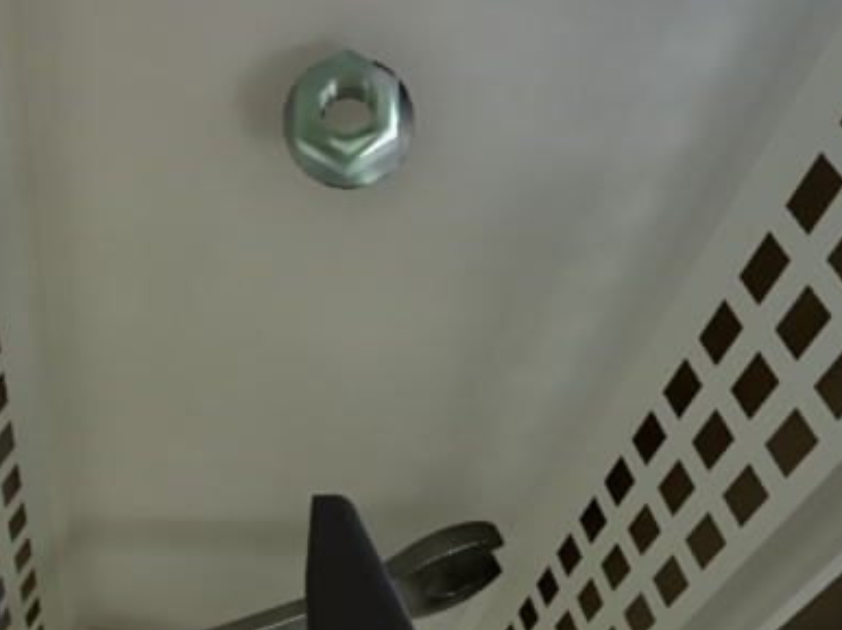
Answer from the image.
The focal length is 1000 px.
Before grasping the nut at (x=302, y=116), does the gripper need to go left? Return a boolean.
False
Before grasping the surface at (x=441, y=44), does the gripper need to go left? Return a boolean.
False
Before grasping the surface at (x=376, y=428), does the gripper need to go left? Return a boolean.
False
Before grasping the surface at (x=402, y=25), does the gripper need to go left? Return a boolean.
False
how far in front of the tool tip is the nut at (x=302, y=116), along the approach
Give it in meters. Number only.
0.057
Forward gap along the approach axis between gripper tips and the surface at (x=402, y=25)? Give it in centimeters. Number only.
6.6
